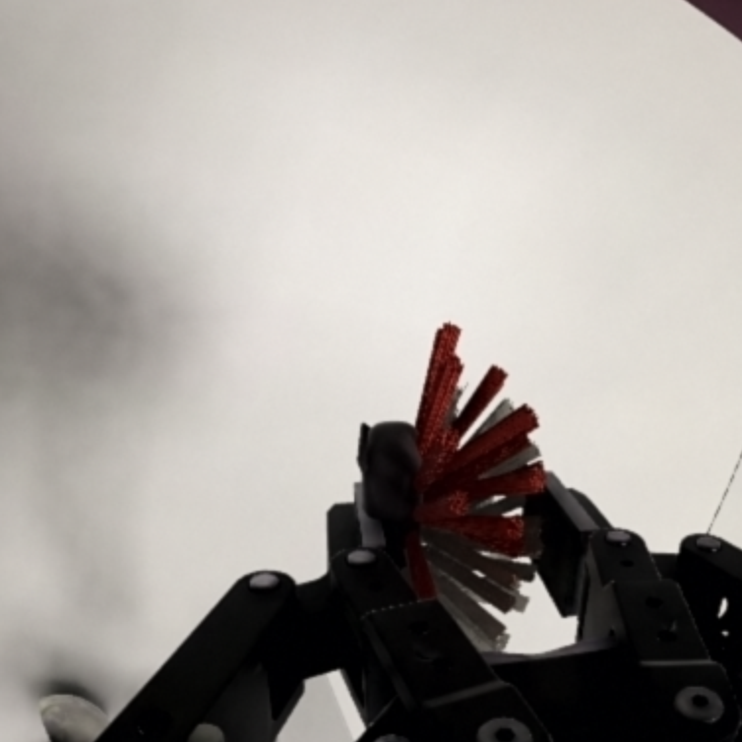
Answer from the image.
Operator check: the silver ladle seen at (77, 715) left or right of TCP? -> left
In the eye-in-hand camera, how far vertically is the silver ladle seen at (77, 715) from the gripper's approach line in m? -> down 0.255
How far is the silver ladle seen at (77, 715) in front of your fingers, counting only the direction they point in m? -> 0.185
